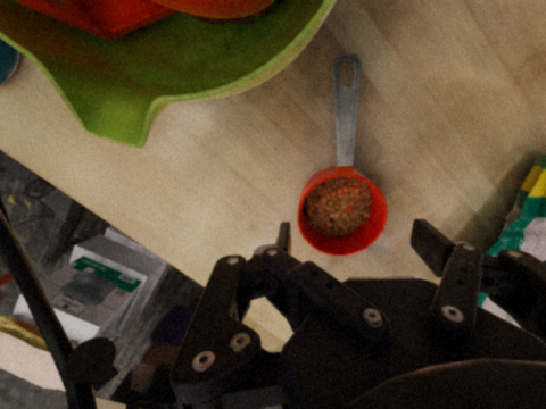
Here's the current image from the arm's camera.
Operator: Of the small red measuring cup at (337, 218) and point (114, 247), which has the smaller depth?
Robot: The small red measuring cup at (337, 218).
Operator: How far away from the viewer does point (207, 373) sit?
Robot: 0.062 m.
Operator: How far from point (60, 285) is the small red measuring cup at (337, 218)?
Robot: 1.279 m.
Operator: Camera-to-point (373, 84) range?
Robot: 0.168 m.
Operator: How far away from the viewer does point (286, 277) sit?
Robot: 0.095 m.
Operator: Let me know how far beyond point (369, 86) point (60, 285) sits along the viewing direction.
Robot: 0.889 m.
